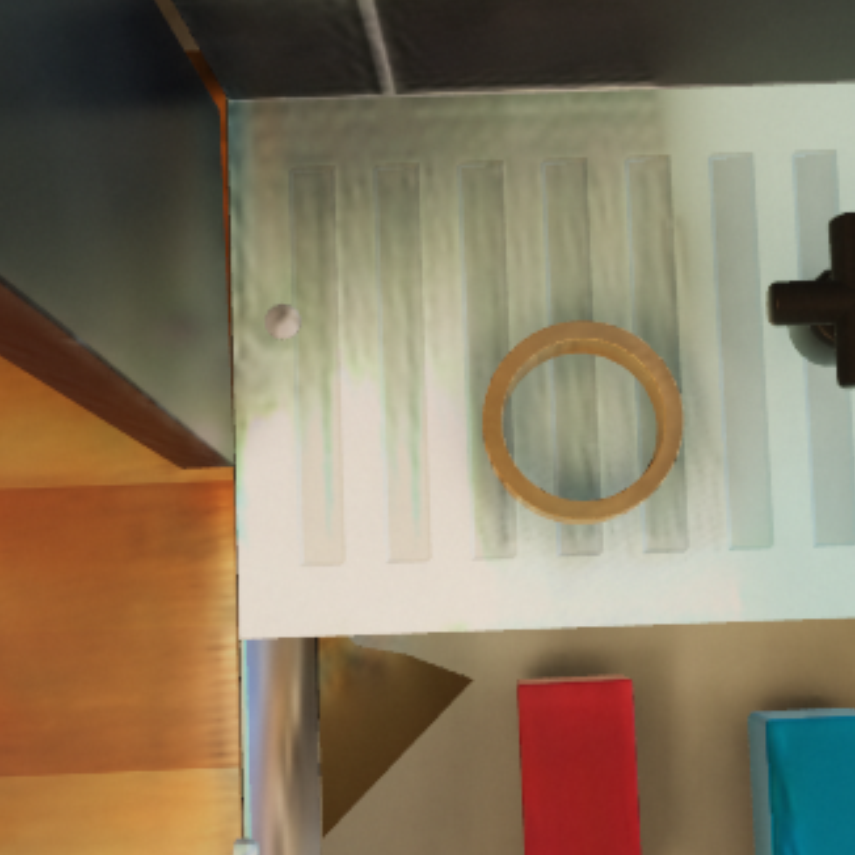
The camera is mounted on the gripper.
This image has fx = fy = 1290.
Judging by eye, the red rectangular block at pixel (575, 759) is 33.0 centimeters from the camera.
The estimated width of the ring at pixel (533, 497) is 4.1 centimeters.
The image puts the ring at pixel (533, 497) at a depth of 25.7 centimeters.
